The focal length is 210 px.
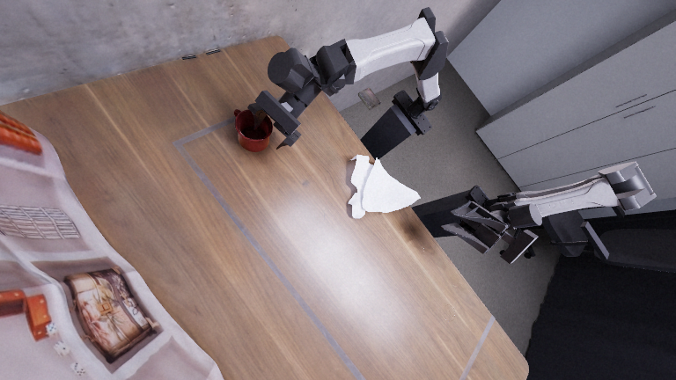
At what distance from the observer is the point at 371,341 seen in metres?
0.588

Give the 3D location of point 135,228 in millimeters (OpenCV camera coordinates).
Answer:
(-448, 85, 473)

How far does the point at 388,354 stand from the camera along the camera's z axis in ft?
1.951

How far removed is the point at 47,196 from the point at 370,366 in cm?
77.2

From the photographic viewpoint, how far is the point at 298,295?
1.819 ft

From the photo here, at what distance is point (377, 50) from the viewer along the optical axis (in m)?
0.435

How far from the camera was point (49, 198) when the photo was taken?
37.4 centimetres

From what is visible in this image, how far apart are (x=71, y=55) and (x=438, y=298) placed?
1.134 metres

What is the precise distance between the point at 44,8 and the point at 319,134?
583 millimetres

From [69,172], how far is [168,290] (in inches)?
12.96

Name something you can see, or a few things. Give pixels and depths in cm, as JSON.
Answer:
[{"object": "white napkin", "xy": [392, 191], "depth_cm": 73.8}]

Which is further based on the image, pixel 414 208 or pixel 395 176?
pixel 395 176

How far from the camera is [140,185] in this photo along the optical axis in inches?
19.61

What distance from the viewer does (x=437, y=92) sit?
27.96 inches

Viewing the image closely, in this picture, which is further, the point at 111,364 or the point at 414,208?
the point at 414,208

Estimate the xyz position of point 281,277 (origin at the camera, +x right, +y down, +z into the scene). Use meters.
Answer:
(-0.146, 0.225, 0.551)

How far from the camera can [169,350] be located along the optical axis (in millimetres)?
373

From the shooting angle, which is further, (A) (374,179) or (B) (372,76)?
(B) (372,76)
